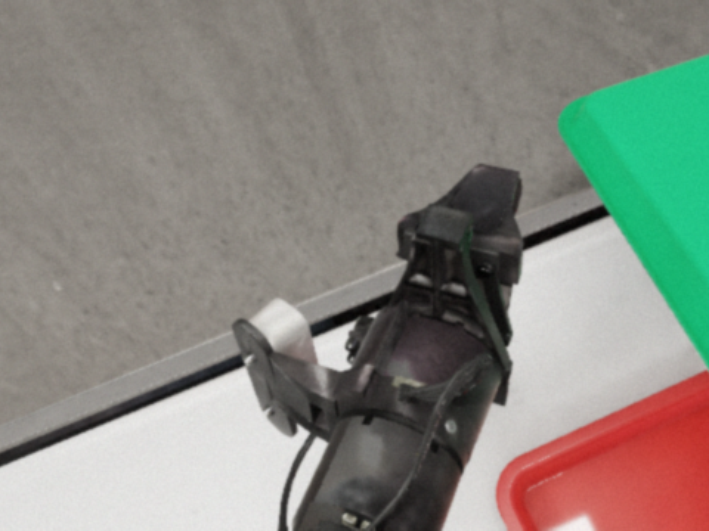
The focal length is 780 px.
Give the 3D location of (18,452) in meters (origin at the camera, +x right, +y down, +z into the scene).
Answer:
(-0.334, 0.186, 0.781)

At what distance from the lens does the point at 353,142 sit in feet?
2.421

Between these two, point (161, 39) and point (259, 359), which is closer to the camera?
point (259, 359)

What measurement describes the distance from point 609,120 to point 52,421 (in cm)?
53.4

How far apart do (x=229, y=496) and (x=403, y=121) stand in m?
0.386

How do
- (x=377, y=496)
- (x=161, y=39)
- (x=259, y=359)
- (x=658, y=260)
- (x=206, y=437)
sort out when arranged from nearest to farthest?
(x=377, y=496) < (x=259, y=359) < (x=658, y=260) < (x=206, y=437) < (x=161, y=39)

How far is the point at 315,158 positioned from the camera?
0.737 metres

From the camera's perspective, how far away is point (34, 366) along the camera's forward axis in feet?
2.289

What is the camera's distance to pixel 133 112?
0.793 meters

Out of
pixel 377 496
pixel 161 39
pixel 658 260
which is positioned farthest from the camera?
pixel 161 39

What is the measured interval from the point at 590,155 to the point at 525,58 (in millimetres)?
263

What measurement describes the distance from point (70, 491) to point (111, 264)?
222 millimetres

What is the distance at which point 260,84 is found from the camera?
782 millimetres

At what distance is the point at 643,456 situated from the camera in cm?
67.5

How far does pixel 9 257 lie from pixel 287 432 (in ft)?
1.541

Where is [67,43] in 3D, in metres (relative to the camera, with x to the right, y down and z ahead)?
(-0.309, -0.239, 0.845)

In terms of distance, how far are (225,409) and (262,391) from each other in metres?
0.392

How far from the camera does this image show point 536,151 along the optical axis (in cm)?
70.3

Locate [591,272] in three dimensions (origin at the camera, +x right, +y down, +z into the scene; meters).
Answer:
(0.229, 0.006, 0.750)

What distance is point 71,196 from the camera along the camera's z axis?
764mm

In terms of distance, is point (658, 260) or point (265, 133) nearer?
point (658, 260)

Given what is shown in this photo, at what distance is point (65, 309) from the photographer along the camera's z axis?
2.348 ft

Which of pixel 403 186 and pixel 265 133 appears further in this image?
pixel 265 133
